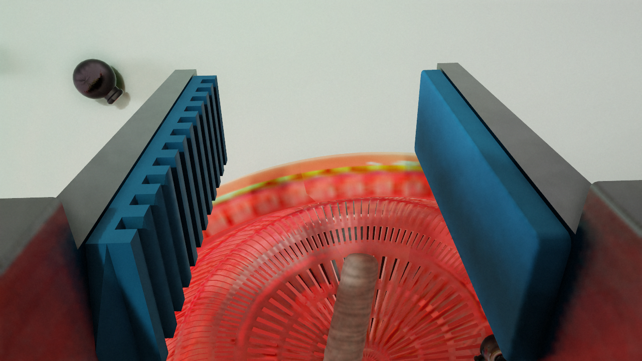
Projected onto the approach axis, the distance from the fingertips to the wrapped trimming knife comes to 8.1 centimeters.
Relative to the jaws, the side-to-side position of the wrapped trimming knife is 1.5 centimeters right.
The horizontal and vertical correction to target the spot at pixel (346, 233) is 1.5 centimeters right and 9.8 centimeters down.
